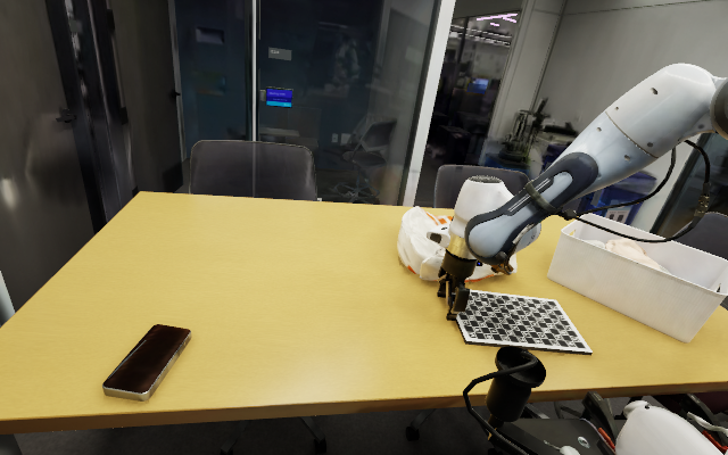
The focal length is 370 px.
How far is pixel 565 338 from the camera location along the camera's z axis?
2.836 ft

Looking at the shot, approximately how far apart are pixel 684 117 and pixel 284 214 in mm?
1076

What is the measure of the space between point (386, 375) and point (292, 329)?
0.22 metres

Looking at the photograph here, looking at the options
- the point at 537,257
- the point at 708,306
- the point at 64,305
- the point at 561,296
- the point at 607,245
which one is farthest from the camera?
the point at 537,257

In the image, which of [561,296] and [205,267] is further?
[561,296]

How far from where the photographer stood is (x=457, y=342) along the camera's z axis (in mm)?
819

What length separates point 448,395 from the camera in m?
0.69

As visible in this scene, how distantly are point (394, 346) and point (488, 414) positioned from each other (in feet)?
4.58

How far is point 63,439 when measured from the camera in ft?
4.86

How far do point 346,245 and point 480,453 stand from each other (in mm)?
1238

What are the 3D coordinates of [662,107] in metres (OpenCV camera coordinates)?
(0.418, -0.168, 0.515)

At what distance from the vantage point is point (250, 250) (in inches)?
41.45

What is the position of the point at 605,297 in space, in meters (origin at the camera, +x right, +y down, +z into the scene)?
(0.670, 0.194, 1.021)

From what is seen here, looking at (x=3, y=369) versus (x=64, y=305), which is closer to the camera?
(x=3, y=369)

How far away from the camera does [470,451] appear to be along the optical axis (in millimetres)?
1669

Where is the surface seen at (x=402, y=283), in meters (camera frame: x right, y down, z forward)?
(0.104, 0.153, 1.002)

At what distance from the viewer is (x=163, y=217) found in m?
1.16

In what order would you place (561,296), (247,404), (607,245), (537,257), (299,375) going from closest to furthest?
1. (247,404)
2. (299,375)
3. (561,296)
4. (607,245)
5. (537,257)

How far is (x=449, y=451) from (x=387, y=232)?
1102 millimetres

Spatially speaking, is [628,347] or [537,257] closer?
[628,347]

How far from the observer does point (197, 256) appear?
992 millimetres

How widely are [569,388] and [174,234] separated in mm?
1068

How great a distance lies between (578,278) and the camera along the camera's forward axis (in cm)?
105.9
